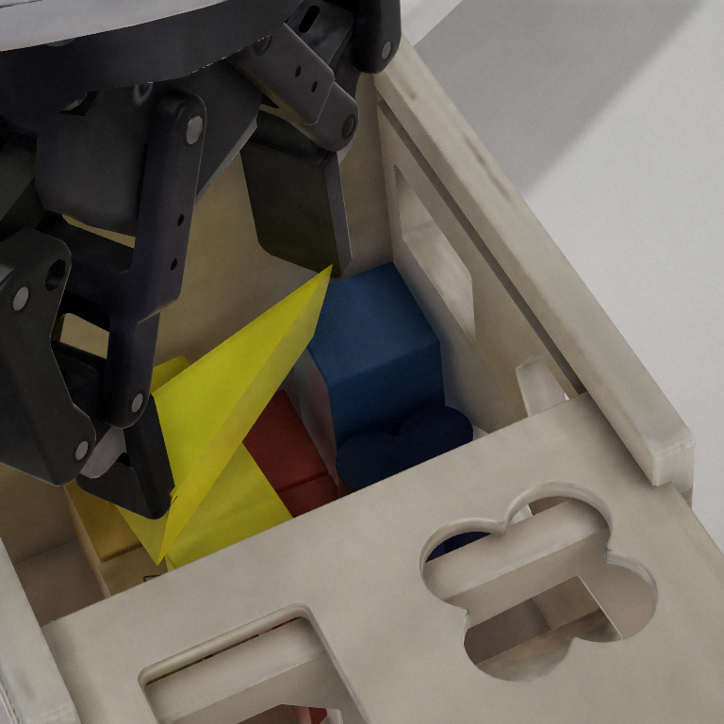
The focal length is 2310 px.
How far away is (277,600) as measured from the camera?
44.8 cm

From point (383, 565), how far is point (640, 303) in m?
0.228

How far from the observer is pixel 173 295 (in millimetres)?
435

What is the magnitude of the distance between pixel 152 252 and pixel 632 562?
0.111 meters

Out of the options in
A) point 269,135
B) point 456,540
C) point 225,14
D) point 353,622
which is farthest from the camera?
point 456,540

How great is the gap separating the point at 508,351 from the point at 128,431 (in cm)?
10.0

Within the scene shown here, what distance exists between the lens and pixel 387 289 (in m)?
0.571

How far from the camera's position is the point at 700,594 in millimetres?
441

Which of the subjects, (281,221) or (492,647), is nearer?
(281,221)

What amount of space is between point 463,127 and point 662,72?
0.731 ft

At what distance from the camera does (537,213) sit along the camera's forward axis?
0.683 meters

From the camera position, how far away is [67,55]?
0.382 m

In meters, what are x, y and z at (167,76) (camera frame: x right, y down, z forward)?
(-0.032, -0.047, 0.385)

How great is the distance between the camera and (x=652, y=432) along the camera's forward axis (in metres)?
0.452

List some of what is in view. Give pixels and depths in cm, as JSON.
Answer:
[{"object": "yellow block", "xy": [209, 429], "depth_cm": 48.7}]

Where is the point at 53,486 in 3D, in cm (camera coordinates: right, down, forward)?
(-7.8, 3.2, 58.5)

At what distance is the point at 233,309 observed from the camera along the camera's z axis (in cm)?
56.7

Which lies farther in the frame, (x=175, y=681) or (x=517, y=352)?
(x=517, y=352)
